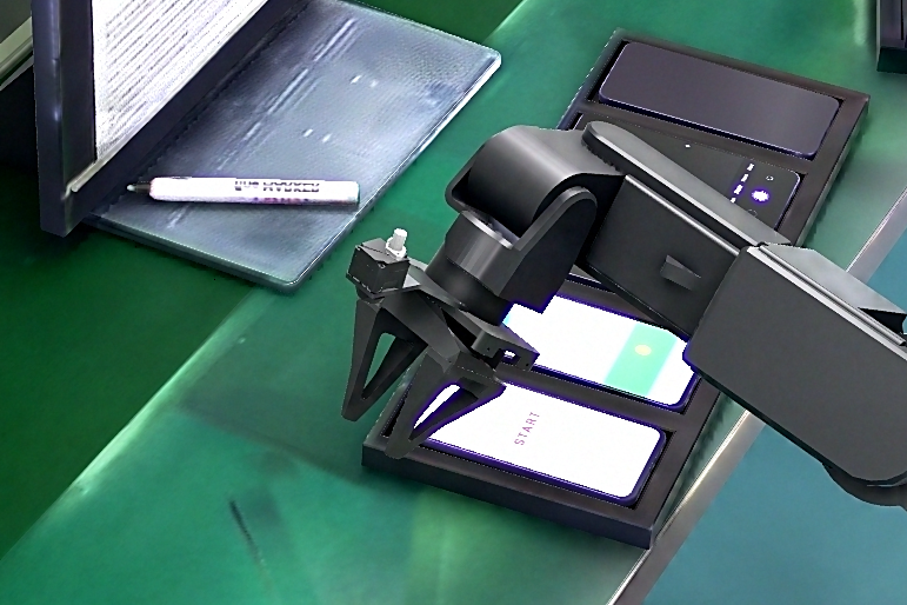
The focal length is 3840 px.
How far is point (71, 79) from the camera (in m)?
2.515
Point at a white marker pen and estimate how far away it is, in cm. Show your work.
Position in the image: (185, 186)
Endpoints: (127, 187), (359, 193)
Size in the image = √((359 - 127)² + (193 - 187)²) = 232 px
True size ≈ 15.9 cm
Distance = focal length × true size / size in the image = 3840 × 15.9 / 232 = 263.2 cm
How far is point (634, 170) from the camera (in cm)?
232.1
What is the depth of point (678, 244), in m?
2.299
